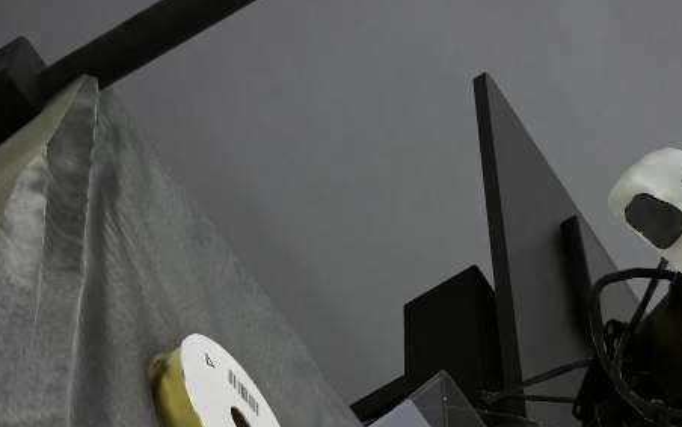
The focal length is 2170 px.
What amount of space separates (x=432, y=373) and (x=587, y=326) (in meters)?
0.170

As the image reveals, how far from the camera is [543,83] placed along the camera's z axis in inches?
120.73

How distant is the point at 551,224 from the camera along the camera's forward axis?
2306 mm

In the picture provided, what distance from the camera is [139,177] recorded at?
1.173 m

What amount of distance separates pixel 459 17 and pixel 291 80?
0.829 ft

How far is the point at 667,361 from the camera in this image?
1097 millimetres

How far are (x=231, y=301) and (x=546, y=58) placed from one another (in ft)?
6.238

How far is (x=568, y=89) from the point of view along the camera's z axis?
3069 millimetres

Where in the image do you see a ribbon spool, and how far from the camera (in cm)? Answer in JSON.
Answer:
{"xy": [202, 415], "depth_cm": 100.3}

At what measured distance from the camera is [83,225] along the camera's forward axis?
3.404 feet

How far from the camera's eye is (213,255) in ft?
3.995

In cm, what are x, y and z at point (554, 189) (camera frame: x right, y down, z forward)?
(24.1, -2.7, 245.2)

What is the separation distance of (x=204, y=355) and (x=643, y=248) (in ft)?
7.133

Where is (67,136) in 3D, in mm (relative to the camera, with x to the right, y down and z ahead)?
(-139, -39, 1104)

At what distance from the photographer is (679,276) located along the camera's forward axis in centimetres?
110.2
